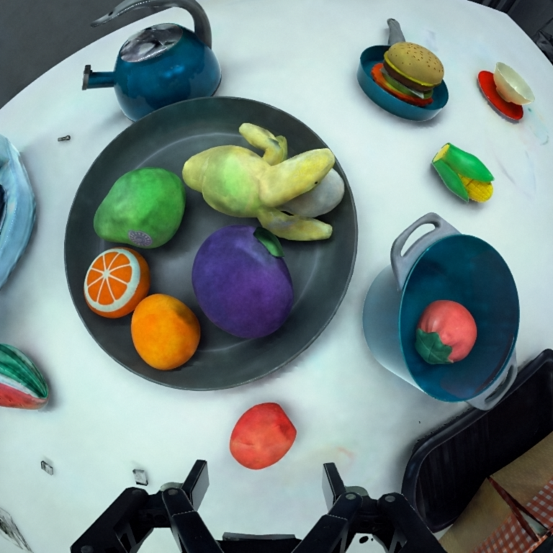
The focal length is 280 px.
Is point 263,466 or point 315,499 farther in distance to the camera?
point 315,499

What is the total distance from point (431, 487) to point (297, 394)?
0.202 m

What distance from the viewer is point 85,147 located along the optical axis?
0.243 metres

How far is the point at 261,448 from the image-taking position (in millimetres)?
165

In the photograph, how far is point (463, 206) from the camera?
0.244 metres

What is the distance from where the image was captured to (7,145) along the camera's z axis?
0.653 ft

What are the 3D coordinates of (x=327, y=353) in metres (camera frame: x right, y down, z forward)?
(0.043, 0.066, 0.226)

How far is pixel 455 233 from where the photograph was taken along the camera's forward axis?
0.510ft

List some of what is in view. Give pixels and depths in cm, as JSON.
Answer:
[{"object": "blue pot", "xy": [449, 255], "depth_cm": 19.9}, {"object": "blue kettle", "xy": [142, 83], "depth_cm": 19.3}, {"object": "purple toy food", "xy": [230, 271], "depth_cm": 16.7}, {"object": "red plate", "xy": [502, 106], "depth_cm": 26.4}, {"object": "green toy food", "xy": [137, 208], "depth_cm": 17.1}, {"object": "light red toy food", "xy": [254, 435], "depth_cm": 17.2}]

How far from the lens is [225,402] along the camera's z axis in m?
0.219

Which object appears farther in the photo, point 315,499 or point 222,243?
point 315,499

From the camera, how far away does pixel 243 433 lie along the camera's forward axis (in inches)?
6.88

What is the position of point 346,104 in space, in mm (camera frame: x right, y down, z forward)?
(76, -187, 253)

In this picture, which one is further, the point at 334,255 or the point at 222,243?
the point at 334,255

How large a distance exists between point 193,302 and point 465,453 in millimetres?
328

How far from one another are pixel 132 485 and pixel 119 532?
20.1 cm

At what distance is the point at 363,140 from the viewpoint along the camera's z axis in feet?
0.815

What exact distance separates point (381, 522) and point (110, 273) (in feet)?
0.766
